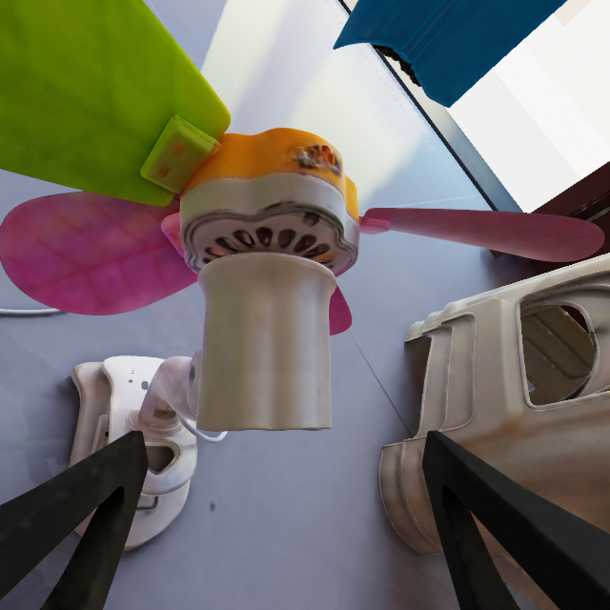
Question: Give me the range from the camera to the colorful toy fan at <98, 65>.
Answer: 0.102 m

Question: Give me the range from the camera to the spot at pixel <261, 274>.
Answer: 0.123 m

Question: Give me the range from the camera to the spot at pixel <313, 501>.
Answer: 0.359 m

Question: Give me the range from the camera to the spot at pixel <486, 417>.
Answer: 0.353 m

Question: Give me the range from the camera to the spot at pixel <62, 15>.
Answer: 0.093 m

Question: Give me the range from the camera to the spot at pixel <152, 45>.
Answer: 0.106 m

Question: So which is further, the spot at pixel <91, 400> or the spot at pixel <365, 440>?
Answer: The spot at pixel <365, 440>

